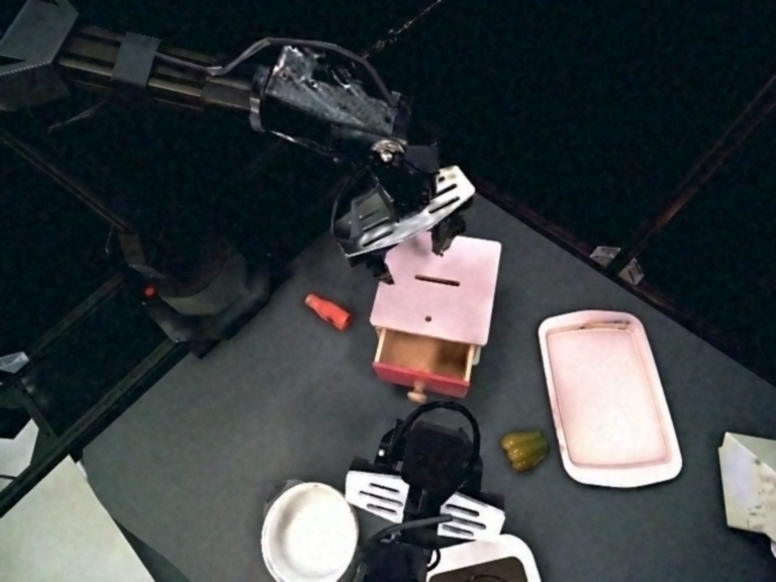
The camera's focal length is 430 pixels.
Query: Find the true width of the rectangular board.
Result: 15.1 centimeters
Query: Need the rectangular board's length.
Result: 23.4 centimeters
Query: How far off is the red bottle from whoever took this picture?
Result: 65.6 centimeters
